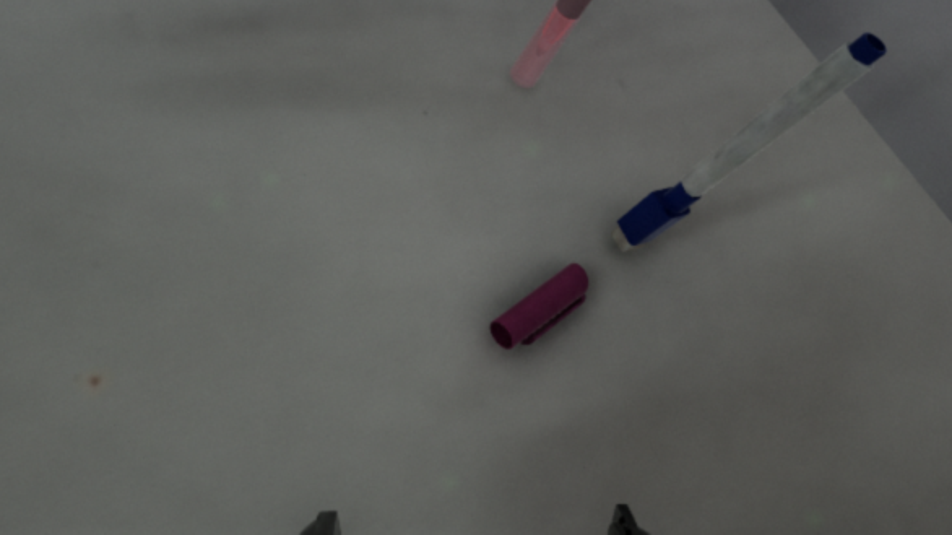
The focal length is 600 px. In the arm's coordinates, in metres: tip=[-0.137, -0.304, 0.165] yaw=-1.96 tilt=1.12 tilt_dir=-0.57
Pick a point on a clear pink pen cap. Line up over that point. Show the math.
Clear pink pen cap: at (556, 34)
Where the gripper would land: (362, 529)
Error right in the image: about 0.060 m
Error up in the image: about 0.178 m
Image right, in the arm's axes = (cos(yaw), sin(yaw)) = (cos(-1.96), sin(-1.96)) = (-0.379, -0.925)
Image up, in the arm's axes = (-sin(yaw), cos(yaw)) = (0.925, -0.379)
Move = error right * image right + error up * image up = 0.060 * (-0.379, -0.925) + 0.178 * (0.925, -0.379) = (0.142, -0.123) m
Goal = tip + move = (-0.137, -0.304) + (0.142, -0.123) = (0.005, -0.427) m
Distance to move = sqrt(0.142^2 + (-0.123)^2) = 0.188 m
Already lined up (within 0.02 m)? 0.188 >= 0.02, so no
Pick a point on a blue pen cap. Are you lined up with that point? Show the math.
Blue pen cap: at (668, 213)
Where the gripper would land: (362, 529)
Error right in the image: about 0.097 m
Error up in the image: about 0.100 m
Image right, in the arm's axes = (cos(yaw), sin(yaw)) = (cos(-1.96), sin(-1.96)) = (-0.379, -0.925)
Image up, in the arm's axes = (-sin(yaw), cos(yaw)) = (0.925, -0.379)
Move = error right * image right + error up * image up = 0.097 * (-0.379, -0.925) + 0.100 * (0.925, -0.379) = (0.056, -0.128) m
Goal = tip + move = (-0.137, -0.304) + (0.056, -0.128) = (-0.081, -0.432) m
Distance to move = sqrt(0.056^2 + (-0.128)^2) = 0.140 m
Lined up (within 0.02 m)? 0.140 >= 0.02, so no
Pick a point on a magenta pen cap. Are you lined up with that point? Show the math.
Magenta pen cap: at (545, 304)
Where the gripper would land: (362, 529)
Error right in the image: about 0.055 m
Error up in the image: about 0.068 m
Image right, in the arm's axes = (cos(yaw), sin(yaw)) = (cos(-1.96), sin(-1.96)) = (-0.379, -0.925)
Image up, in the arm's axes = (-sin(yaw), cos(yaw)) = (0.925, -0.379)
Move = error right * image right + error up * image up = 0.055 * (-0.379, -0.925) + 0.068 * (0.925, -0.379) = (0.042, -0.077) m
Goal = tip + move = (-0.137, -0.304) + (0.042, -0.077) = (-0.095, -0.381) m
Distance to move = sqrt(0.042^2 + (-0.077)^2) = 0.088 m
Lined up (within 0.02 m)? 0.088 >= 0.02, so no
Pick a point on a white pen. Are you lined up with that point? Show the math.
White pen: at (798, 104)
Where the gripper would land: (362, 529)
Error right in the image: about 0.097 m
Error up in the image: about 0.104 m
Image right, in the arm's axes = (cos(yaw), sin(yaw)) = (cos(-1.96), sin(-1.96)) = (-0.379, -0.925)
Image up, in the arm's axes = (-sin(yaw), cos(yaw)) = (0.925, -0.379)
Move = error right * image right + error up * image up = 0.097 * (-0.379, -0.925) + 0.104 * (0.925, -0.379) = (0.059, -0.129) m
Goal = tip + move = (-0.137, -0.304) + (0.059, -0.129) = (-0.078, -0.433) m
Distance to move = sqrt(0.059^2 + (-0.129)^2) = 0.142 m
Lined up (within 0.02 m)? 0.142 >= 0.02, so no
